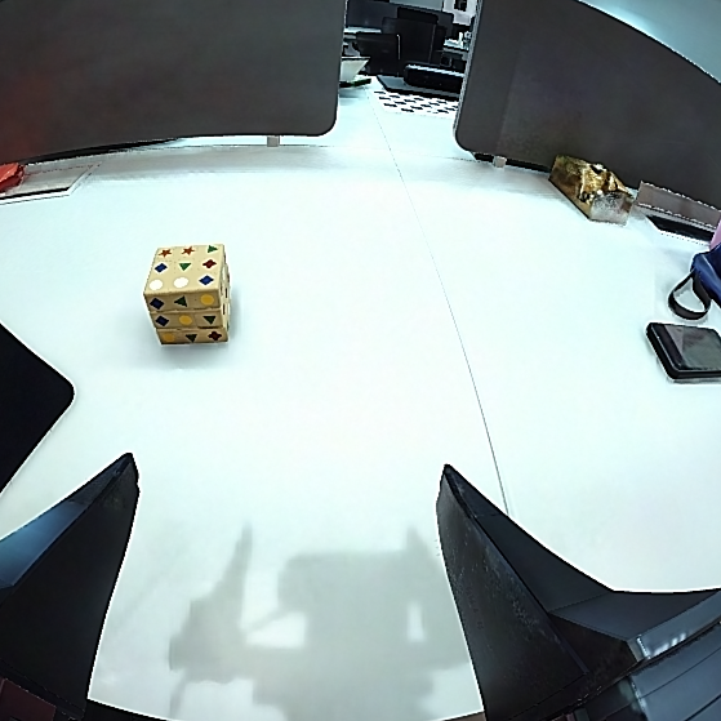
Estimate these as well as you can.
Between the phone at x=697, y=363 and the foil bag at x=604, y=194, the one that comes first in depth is the phone.
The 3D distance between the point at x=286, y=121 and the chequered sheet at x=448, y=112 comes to 19.6 in.
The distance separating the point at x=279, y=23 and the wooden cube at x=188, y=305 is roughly 17.6 in.
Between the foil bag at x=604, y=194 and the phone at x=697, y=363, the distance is 12.8 in.
